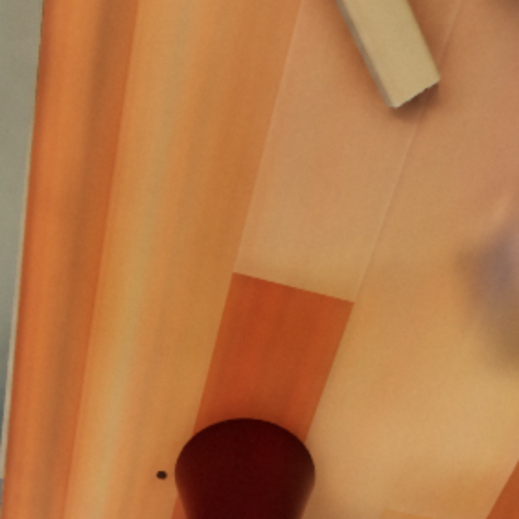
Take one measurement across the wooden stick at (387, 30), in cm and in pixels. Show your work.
Actual size ≈ 1.2 cm
Edges: (357, 45), (415, 17)
Size in the image = √((415 − 357)² + (45 − 17)²) = 64 px
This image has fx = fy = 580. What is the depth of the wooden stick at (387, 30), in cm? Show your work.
Depth = focal length × actual size ÷ size in the image = 580 × 1.2 ÷ 64 = 10.9 cm
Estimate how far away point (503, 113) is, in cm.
12.3
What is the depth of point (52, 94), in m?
0.12
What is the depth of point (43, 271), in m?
0.14
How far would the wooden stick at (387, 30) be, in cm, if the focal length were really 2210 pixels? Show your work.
Depth = focal length × actual size ÷ size in the image = 2210 × 1.2 ÷ 64 = 41.4 cm
